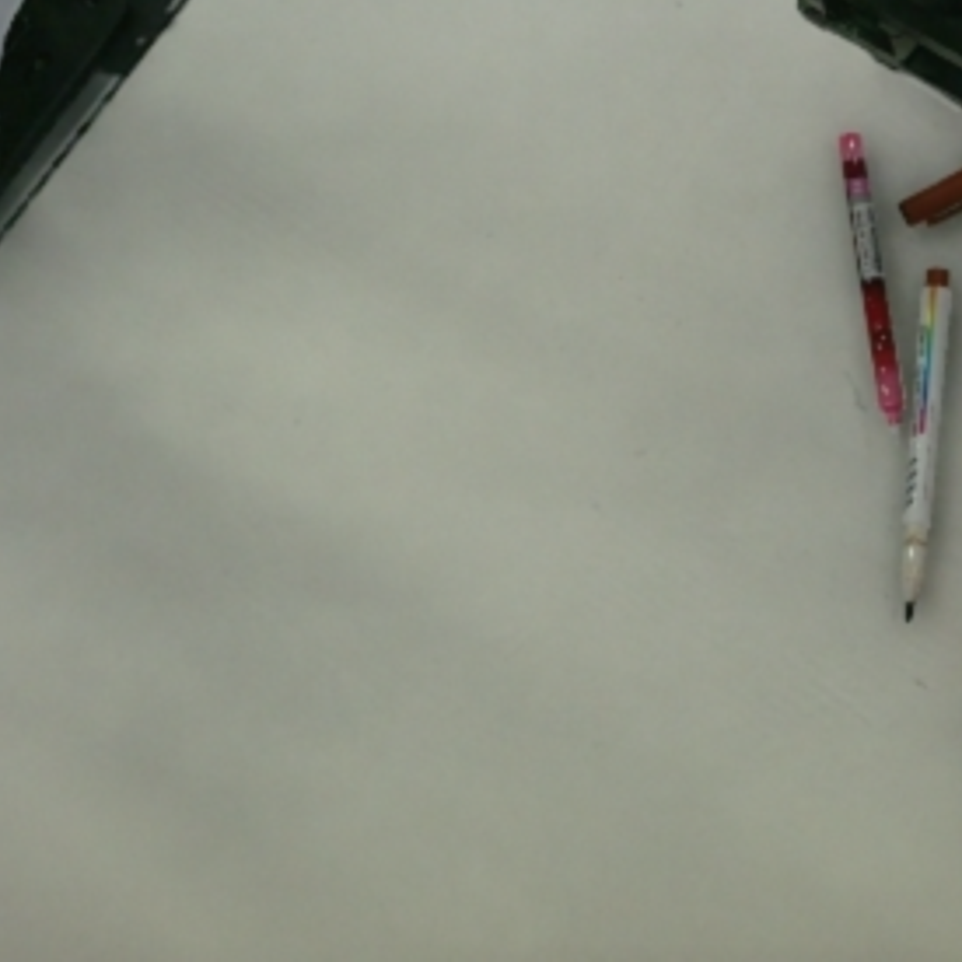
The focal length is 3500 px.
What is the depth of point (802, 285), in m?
1.339
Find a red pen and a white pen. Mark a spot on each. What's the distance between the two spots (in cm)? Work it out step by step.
Red pen: pixel (865, 250), depth: about 133.0 cm
White pen: pixel (939, 292), depth: about 132.3 cm
Offset across the image: about 3.2 cm
Depth offset = 133.0 - 132.3 = 0.7 cm
Total distance = sqrt(offset across the image^2 + depth offset^2) = sqrt(3.2^2 + 0.7^2) = 3.3 cm
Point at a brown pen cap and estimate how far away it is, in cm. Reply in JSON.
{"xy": [932, 197], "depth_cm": 133.2}
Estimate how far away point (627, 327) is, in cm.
133.9
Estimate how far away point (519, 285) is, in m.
1.347
